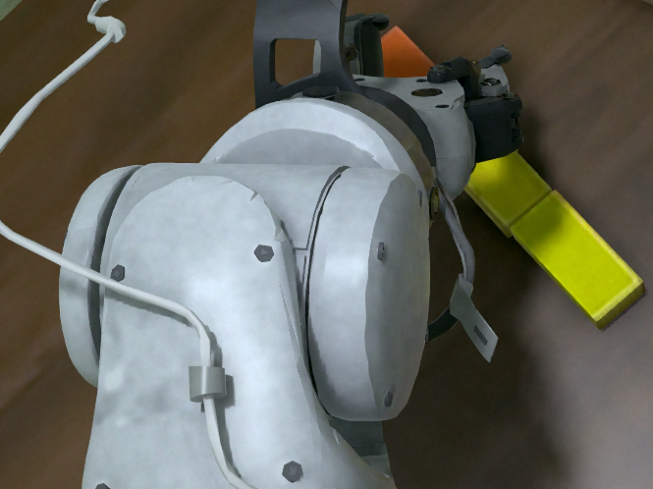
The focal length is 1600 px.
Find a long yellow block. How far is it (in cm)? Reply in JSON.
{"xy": [560, 228], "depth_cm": 73.3}
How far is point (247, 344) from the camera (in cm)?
43.0
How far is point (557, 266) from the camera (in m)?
0.727
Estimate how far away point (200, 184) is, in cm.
45.2
